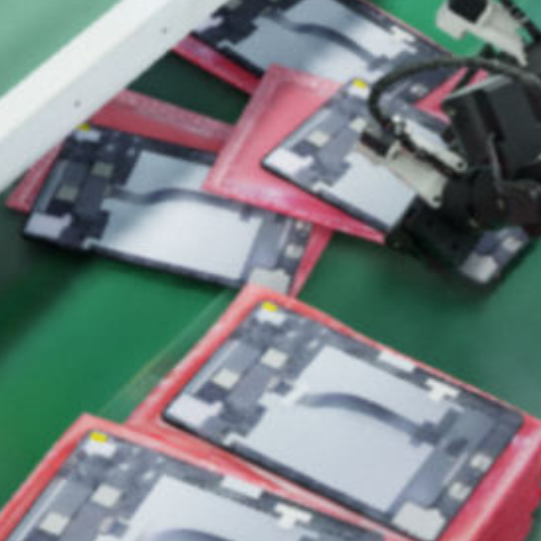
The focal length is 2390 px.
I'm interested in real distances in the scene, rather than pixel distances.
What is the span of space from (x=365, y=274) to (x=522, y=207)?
264 millimetres

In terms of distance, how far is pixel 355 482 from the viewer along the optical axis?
6.197 ft

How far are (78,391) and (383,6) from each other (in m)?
0.61

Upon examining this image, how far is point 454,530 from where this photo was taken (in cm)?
186.2

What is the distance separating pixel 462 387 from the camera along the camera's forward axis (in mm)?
1967

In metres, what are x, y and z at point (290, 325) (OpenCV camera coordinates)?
(0.017, 0.047, 2.012)

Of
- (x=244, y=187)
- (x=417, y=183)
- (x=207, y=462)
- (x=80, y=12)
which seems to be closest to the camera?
(x=80, y=12)

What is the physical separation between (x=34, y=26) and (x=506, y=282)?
674mm

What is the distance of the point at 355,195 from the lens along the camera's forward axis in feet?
7.29

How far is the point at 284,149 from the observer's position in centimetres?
225.5

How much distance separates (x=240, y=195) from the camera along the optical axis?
2217 mm

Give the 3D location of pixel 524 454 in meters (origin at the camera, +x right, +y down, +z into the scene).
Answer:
(0.204, 0.148, 1.923)

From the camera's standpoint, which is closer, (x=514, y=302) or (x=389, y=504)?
(x=389, y=504)

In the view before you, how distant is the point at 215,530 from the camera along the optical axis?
69.91 inches

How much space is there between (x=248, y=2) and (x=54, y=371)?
1.726 ft

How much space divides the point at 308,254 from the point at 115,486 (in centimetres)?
44.6

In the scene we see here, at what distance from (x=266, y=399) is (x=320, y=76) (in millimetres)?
503

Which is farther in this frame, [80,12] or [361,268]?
[361,268]

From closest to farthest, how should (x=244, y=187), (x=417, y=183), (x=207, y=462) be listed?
1. (x=207, y=462)
2. (x=417, y=183)
3. (x=244, y=187)

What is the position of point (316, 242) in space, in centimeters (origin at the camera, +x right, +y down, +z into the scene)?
(4.2, -2.5, 219.7)

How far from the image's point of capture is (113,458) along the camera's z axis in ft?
5.99

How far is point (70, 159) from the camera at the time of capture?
2.24 metres

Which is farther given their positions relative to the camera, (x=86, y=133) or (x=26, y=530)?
(x=86, y=133)
